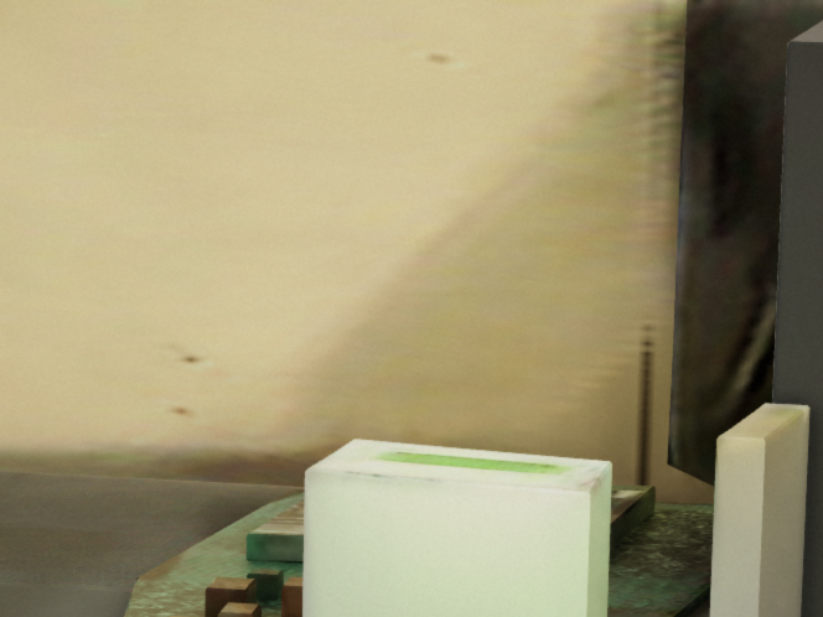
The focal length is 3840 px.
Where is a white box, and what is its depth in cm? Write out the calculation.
Location: (465, 574)
Endpoints: (302, 586), (607, 613)
Apparent span = √((607 − 302)² + (613 − 586)²) = 306 px
Real span ≈ 16.3 cm
Distance = focal length × real span ÷ apparent span = 3840 × 16.3 ÷ 306 = 204.5 cm
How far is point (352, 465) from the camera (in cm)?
204.7
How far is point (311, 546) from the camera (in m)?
2.042
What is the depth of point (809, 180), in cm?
212.2
